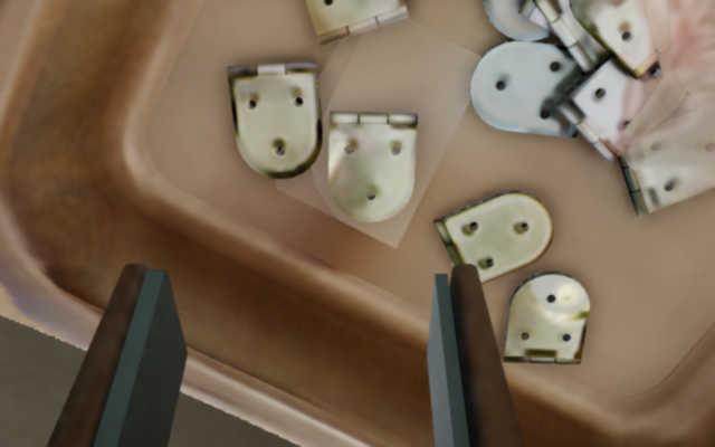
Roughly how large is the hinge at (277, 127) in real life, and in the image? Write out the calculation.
Real span ≈ 4.3 cm
Endpoints: (271, 63), (282, 178)
Span in pixels = √((282 − 271)² + (178 − 63)²) = 116 px
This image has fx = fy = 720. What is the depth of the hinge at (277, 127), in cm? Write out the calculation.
Distance = focal length × real span ÷ span in pixels = 720 × 4.3 ÷ 116 = 26.7 cm
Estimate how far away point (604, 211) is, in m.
0.29
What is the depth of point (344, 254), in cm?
29.6
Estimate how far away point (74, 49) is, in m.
0.22
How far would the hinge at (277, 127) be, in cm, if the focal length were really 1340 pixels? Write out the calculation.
Distance = focal length × real span ÷ span in pixels = 1340 × 4.3 ÷ 116 = 49.7 cm
